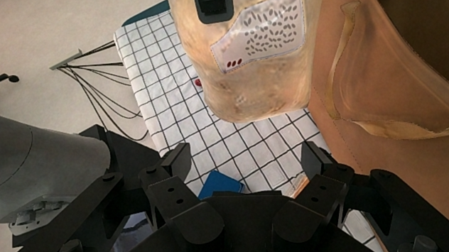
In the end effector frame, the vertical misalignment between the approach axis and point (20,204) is six inches down.
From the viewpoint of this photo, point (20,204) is twelve inches away.
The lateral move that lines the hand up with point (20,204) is fifteen inches to the left.
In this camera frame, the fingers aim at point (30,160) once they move down.
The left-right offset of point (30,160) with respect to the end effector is thirteen inches to the left.
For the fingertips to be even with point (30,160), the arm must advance five inches.
